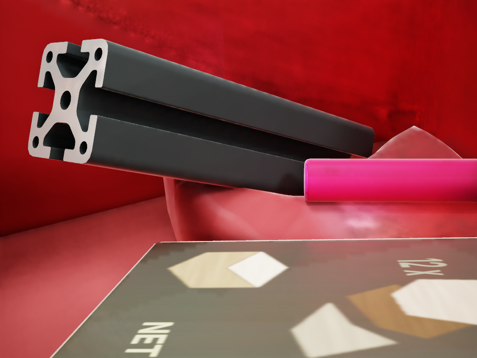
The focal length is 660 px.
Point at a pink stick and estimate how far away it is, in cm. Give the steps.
Position in the image: (380, 187)
Endpoints: (390, 159), (390, 201)
Apparent span = 201 - 159 = 42 px
Actual span: about 1.6 cm
Distance from the camera = focal length * actual span / apparent span = 660 * 1.6 / 42 = 25.1 cm
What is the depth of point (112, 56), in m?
0.20
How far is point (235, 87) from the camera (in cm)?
24.4
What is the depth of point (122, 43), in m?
0.30
